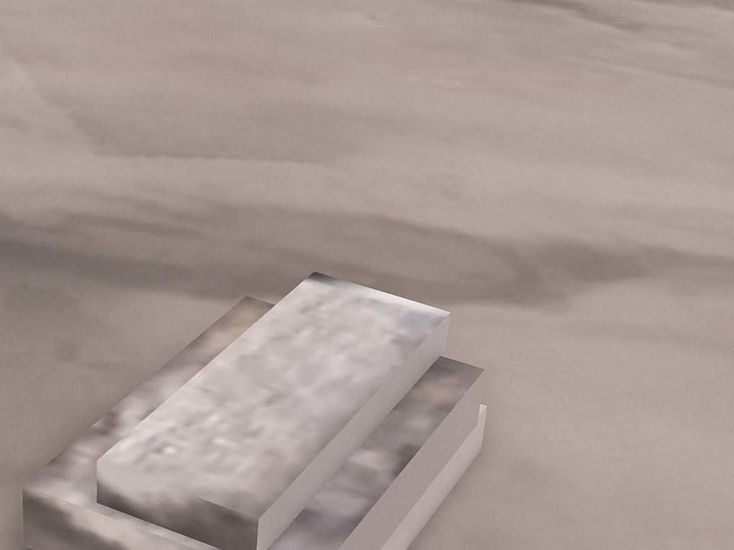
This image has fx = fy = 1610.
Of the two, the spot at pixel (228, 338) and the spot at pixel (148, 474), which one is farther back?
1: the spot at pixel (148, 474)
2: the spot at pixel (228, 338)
2

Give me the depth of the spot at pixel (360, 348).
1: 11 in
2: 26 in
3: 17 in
1

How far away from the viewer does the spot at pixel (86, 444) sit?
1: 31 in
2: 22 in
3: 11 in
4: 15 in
3

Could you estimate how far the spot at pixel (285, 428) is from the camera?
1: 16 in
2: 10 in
2

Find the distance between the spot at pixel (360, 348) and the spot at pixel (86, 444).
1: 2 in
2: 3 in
1

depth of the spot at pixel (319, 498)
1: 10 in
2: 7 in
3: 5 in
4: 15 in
1

